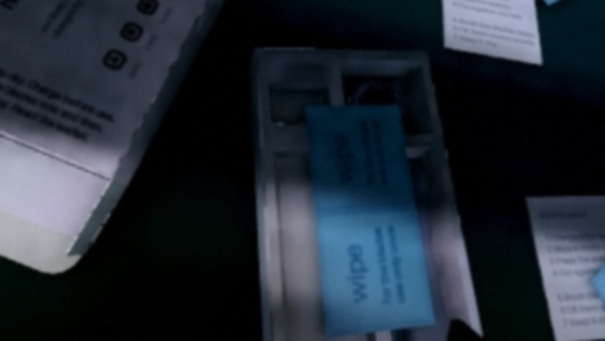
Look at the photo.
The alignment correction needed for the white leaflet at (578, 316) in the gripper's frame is 16.0 cm right and 7.4 cm down.
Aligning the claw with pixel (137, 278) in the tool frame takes 7.0 cm left and 3.2 cm down.
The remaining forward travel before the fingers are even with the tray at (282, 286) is 4.6 cm.
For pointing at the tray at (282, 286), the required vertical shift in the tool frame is down.
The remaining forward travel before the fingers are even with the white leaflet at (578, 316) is 7.2 cm.
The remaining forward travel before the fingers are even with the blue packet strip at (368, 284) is 5.0 cm.
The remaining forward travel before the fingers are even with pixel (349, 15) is 16.9 cm.
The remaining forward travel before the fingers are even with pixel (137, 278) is 5.7 cm.
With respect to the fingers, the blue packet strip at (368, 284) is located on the right.
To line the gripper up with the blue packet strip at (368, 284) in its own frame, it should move 3.7 cm right and 2.9 cm down.
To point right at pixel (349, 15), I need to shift 4.1 cm right and 7.4 cm up.
